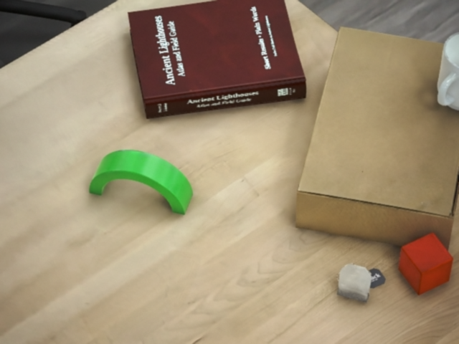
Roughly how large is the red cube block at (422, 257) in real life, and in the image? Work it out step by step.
True span ≈ 7.1 cm
Opposite edges: (414, 240), (437, 286)
Span in the image = √((437 - 414)² + (286 - 240)²) = 51 px
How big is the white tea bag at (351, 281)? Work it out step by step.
True span ≈ 4.3 cm
Opposite edges: (338, 279), (369, 285)
Span in the image = √((369 - 338)² + (285 - 279)²) = 32 px
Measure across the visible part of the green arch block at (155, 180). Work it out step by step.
True span ≈ 13.7 cm
Opposite edges: (97, 168), (192, 189)
Span in the image = √((192 - 97)² + (189 - 168)²) = 97 px
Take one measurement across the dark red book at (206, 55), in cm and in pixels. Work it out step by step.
True span ≈ 24.4 cm
Opposite edges: (135, 65), (295, 44)
Span in the image = √((295 - 135)² + (65 - 44)²) = 161 px
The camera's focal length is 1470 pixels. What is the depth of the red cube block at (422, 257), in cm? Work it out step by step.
Distance from the camera = focal length · true span / span in the image = 1470 · 7.1 / 51 = 204.6 cm
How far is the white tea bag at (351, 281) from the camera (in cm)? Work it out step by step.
Distance from the camera = focal length · true span / span in the image = 1470 · 4.3 / 32 = 197.5 cm
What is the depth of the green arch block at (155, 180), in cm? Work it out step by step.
Distance from the camera = focal length · true span / span in the image = 1470 · 13.7 / 97 = 207.6 cm
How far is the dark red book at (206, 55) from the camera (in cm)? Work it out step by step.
Distance from the camera = focal length · true span / span in the image = 1470 · 24.4 / 161 = 222.8 cm
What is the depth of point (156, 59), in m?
2.219
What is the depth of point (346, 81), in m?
2.119
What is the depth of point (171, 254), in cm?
203.2
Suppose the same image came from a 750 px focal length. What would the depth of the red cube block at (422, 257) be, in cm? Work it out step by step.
Distance from the camera = focal length · true span / span in the image = 750 · 7.1 / 51 = 104.4 cm
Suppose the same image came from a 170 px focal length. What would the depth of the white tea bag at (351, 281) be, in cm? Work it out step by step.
Distance from the camera = focal length · true span / span in the image = 170 · 4.3 / 32 = 22.8 cm
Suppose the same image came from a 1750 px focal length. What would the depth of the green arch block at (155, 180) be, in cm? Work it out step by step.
Distance from the camera = focal length · true span / span in the image = 1750 · 13.7 / 97 = 247.2 cm
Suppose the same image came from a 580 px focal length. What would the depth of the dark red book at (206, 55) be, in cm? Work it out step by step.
Distance from the camera = focal length · true span / span in the image = 580 · 24.4 / 161 = 87.9 cm
